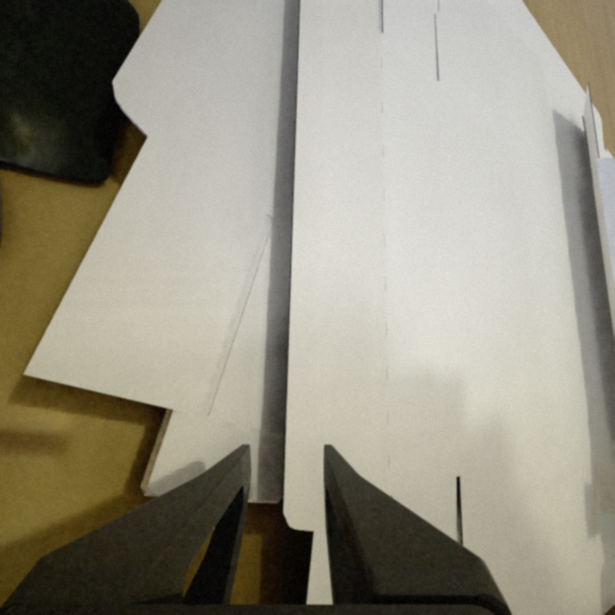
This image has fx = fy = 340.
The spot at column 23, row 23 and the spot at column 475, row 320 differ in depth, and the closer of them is the spot at column 23, row 23.
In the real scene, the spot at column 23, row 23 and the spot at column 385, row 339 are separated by 231 mm, point to point.
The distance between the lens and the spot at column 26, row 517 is 133 mm.
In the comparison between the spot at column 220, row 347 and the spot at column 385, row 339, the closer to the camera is the spot at column 220, row 347.
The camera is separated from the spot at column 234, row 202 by 169 mm.
